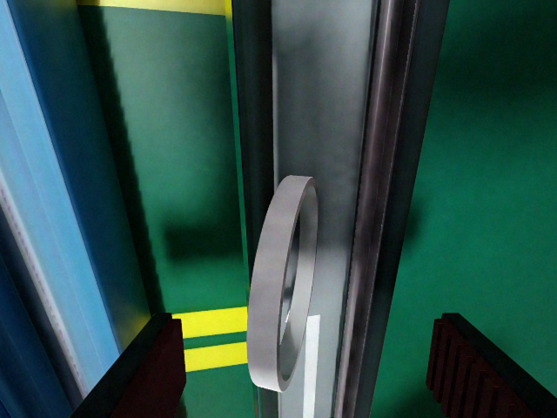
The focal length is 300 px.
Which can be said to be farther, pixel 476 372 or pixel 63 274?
pixel 63 274

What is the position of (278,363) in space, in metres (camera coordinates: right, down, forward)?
(0.000, 0.046, 0.089)

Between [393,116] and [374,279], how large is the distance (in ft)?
0.226

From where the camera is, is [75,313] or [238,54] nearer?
[238,54]

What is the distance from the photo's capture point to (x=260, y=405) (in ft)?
0.496

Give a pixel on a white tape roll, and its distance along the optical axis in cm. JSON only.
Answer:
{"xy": [275, 375], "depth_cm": 9.0}

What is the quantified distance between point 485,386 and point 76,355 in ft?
0.649

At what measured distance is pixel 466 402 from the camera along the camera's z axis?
0.219 feet

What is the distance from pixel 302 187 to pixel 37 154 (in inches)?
3.13

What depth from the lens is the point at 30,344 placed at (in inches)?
6.13

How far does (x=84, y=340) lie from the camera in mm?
166

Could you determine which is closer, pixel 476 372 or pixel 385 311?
pixel 476 372

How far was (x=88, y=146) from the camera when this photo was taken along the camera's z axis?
0.352ft

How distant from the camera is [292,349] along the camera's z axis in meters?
0.135

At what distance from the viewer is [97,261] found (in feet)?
0.353

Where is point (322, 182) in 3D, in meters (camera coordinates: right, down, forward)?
(0.023, -0.014, 0.153)

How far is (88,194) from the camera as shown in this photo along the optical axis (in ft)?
0.342

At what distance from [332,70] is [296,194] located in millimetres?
68
